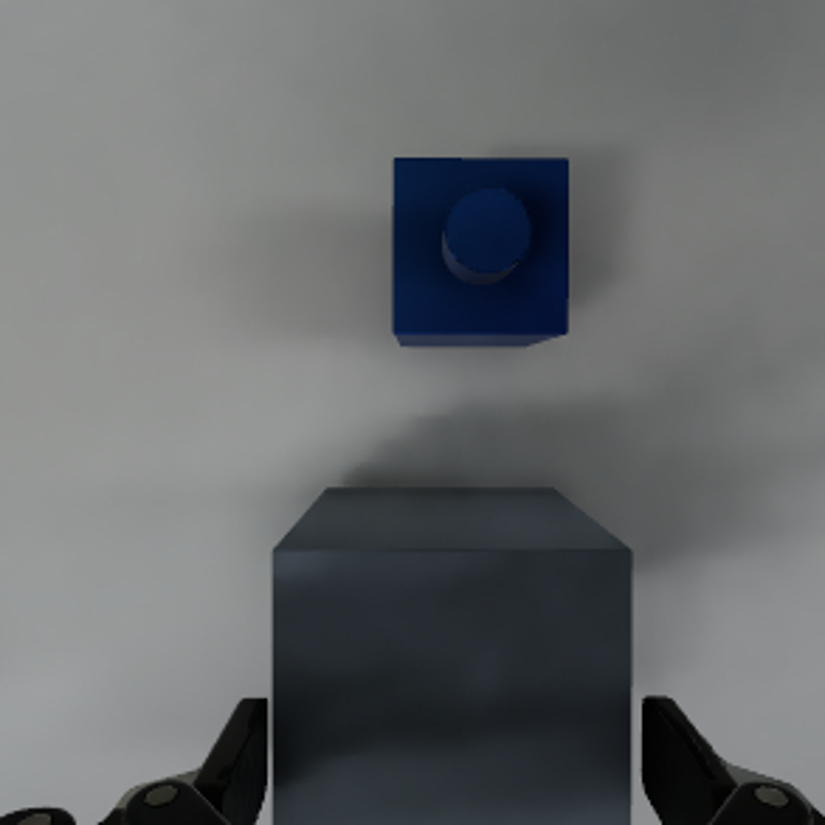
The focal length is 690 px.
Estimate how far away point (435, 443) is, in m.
0.245
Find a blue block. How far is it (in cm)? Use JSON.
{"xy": [482, 229], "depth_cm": 15.6}
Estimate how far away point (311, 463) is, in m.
0.245
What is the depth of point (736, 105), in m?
0.244
